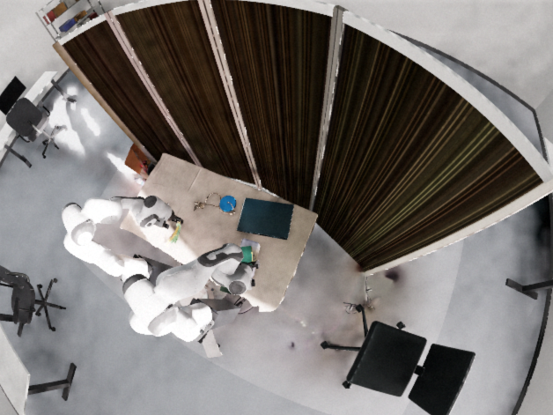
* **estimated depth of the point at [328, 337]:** 1.77 meters
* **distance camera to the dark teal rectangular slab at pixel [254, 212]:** 1.46 meters
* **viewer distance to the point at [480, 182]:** 0.53 meters
